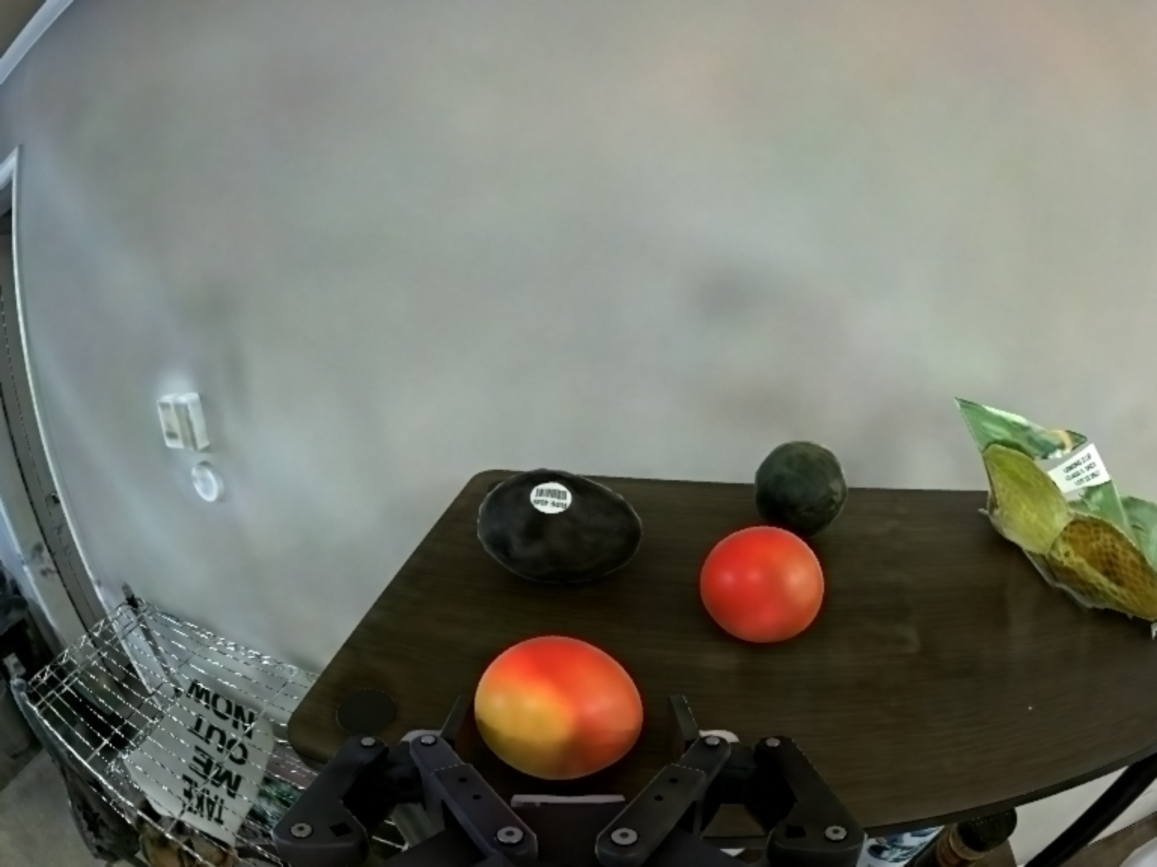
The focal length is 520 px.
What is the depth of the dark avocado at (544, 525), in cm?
28.4
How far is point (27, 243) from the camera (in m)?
0.613
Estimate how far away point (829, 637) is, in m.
0.235
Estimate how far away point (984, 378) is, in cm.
43.7
